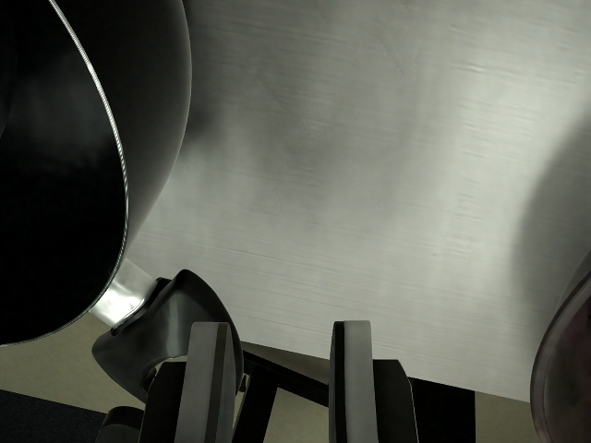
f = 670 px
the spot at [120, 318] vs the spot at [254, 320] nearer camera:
The spot at [120, 318].
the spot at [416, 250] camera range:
35.7 cm.
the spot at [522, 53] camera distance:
27.7 cm.
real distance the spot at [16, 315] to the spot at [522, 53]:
25.7 cm.
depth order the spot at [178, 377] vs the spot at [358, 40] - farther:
The spot at [358, 40].
